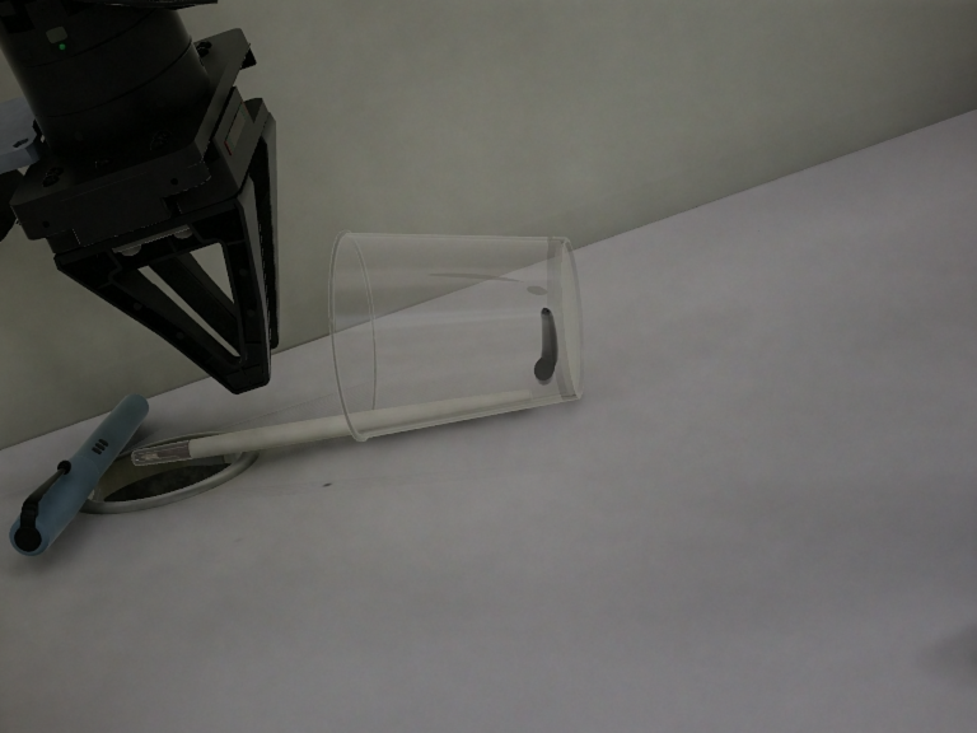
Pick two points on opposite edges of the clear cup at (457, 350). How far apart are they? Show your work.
Actual size ≈ 6.1 cm
Endpoints: (451, 235), (461, 419)
Apparent size = √((461 - 451)² + (419 - 235)²) = 184 px
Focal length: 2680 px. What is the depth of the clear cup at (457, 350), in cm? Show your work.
Distance = focal length · actual size / apparent size = 2680 · 6.1 / 184 = 88.8 cm
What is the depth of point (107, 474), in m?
0.950
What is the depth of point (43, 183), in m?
0.845
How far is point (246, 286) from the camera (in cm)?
89.0
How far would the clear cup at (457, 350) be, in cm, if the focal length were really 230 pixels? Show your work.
Distance = focal length · actual size / apparent size = 230 · 6.1 / 184 = 7.6 cm
